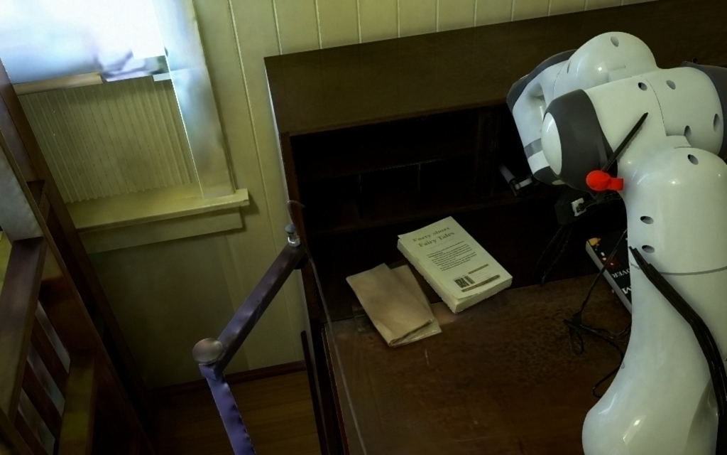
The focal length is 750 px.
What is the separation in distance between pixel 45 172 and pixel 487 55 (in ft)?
3.058

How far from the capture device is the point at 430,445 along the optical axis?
47.18 inches

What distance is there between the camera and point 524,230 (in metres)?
1.487

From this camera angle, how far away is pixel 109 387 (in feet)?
4.982

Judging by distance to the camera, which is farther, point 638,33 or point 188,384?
point 188,384

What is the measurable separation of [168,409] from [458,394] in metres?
1.215

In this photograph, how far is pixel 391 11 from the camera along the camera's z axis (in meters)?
1.536

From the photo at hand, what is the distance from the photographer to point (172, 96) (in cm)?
163.3

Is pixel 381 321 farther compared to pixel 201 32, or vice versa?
pixel 201 32

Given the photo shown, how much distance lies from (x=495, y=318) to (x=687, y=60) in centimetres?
62.9

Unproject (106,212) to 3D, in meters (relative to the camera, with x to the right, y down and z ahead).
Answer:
(-0.597, -0.034, 1.734)

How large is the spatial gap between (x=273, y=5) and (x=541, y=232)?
2.281ft

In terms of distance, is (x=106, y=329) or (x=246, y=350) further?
(x=246, y=350)

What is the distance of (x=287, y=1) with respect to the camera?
147.8cm

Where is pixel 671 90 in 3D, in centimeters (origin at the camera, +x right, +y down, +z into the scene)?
(31.4, -13.9, 76.1)

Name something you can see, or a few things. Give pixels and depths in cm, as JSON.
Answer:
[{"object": "cream book", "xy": [433, 252], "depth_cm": 142.0}, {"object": "brown paper", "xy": [414, 318], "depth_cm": 132.7}]

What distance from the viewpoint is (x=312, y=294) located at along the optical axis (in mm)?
1331

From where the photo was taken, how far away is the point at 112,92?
1595 millimetres
